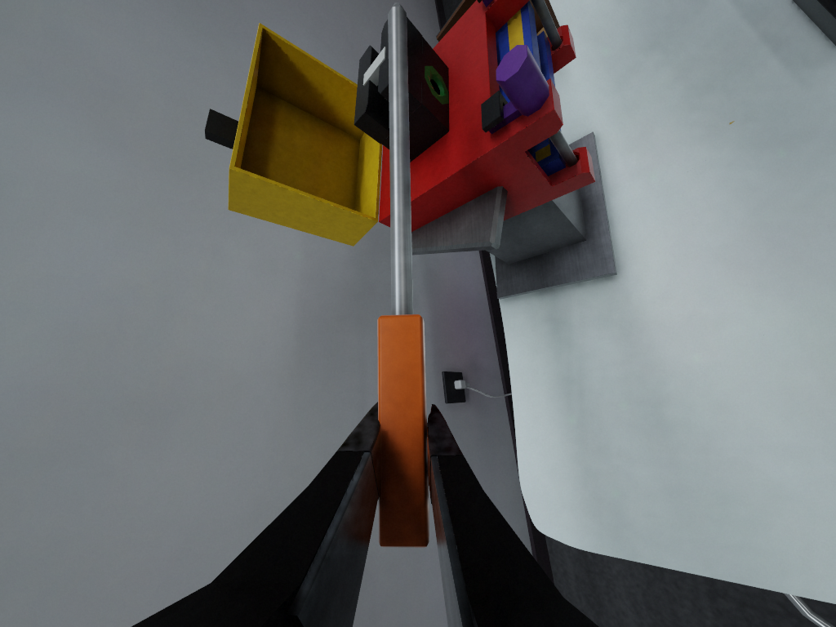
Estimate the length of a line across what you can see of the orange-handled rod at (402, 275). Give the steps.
Real span ≈ 20.7 cm
Edges: (400, 3), (404, 546)
Span in pixels = sqrt((404 - 400)^2 + (546 - 3)^2) = 543 px
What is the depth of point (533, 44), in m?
0.183
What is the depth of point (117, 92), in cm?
44.3
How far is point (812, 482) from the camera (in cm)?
19.2
